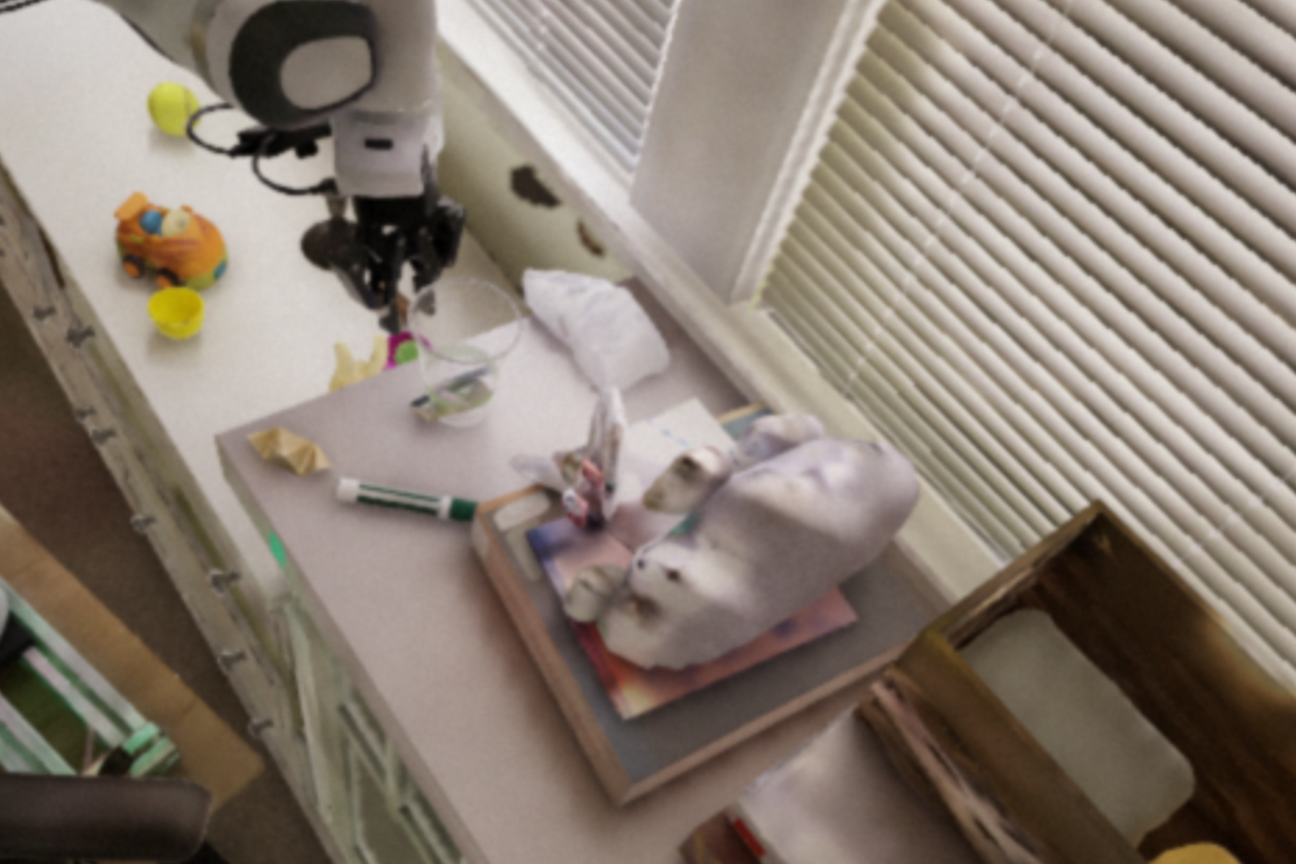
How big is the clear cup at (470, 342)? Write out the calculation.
Real span ≈ 10.7 cm
Endpoints: (452, 279), (488, 403)
Span in the image = sqrt((488 - 452)^2 + (403 - 279)^2) = 129 px
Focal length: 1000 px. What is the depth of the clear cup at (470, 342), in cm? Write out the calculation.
Depth = focal length * real span / span in the image = 1000 * 10.7 / 129 = 82.9 cm
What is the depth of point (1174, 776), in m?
0.622
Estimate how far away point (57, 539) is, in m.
1.911
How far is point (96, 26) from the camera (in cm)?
141.0
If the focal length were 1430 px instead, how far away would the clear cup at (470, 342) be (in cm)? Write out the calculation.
Depth = focal length * real span / span in the image = 1430 * 10.7 / 129 = 118.6 cm
